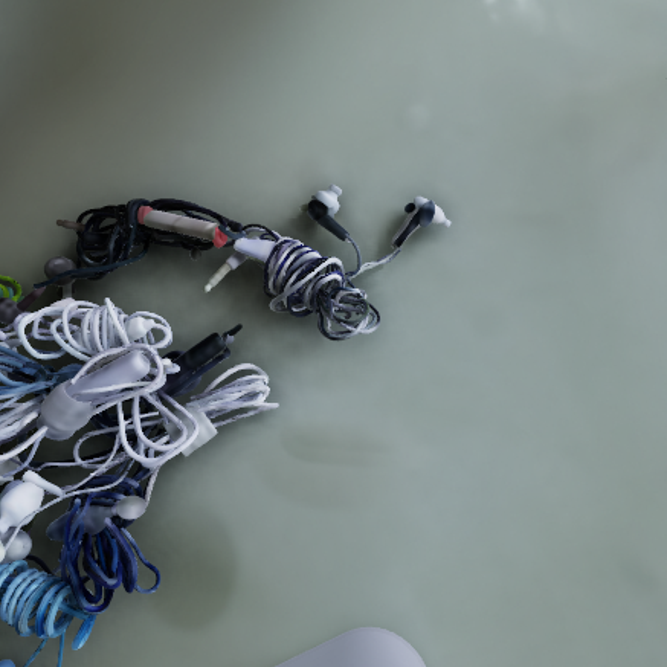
> Can you tell how far the navy earphones at (86, 525) is from the camera? (in centimeters) Digits only.
19.1
> If I drew a straight line from the black earphones at (133, 225) to the surface at (138, 490), how long would it be? (in centimeters) Digits only.
10.6
> Which is the far one, the wound white earphones at (63, 310) or the surface at (5, 516)?
wound white earphones at (63, 310)
> Checking: how far is the black earphones at (133, 225) from my camera right now? (in centimeters) Digits only.
22.2
> Quick one: depth of the surface at (98, 547)? (in centimeters) Digits only.
19.4
> Please give distance of the wound white earphones at (63, 310) from the navy earphones at (86, 525). (in centimeters) Digits only.
8.2
> So how far is the surface at (5, 516) from the surface at (17, 538)? (in centimeters) Digits only.
1.0
> Estimate depth: the surface at (31, 615). (in centimeters) Digits only.
18.8
